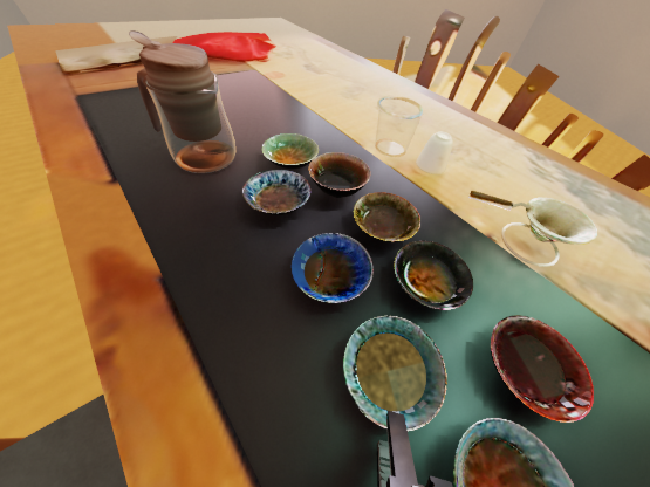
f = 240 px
The blue-brown glazed bowl near (279, 184) lies at roughly 34.0cm from the camera.
In terms of distance to the camera, between the glass teapot near (198, 104) and the bright blue tea cup near (329, 269) the larger belongs to the glass teapot.
From where the picture was taken, the turquoise tea cup near (383, 377) is about 19.2cm away.
The brown glazed bowl near (349, 175) and the bright blue tea cup near (329, 269) are 16.3cm apart.
The offset in depth of the brown glazed bowl near (349, 175) relative to the dark red container near (532, 354) is 14.6cm.
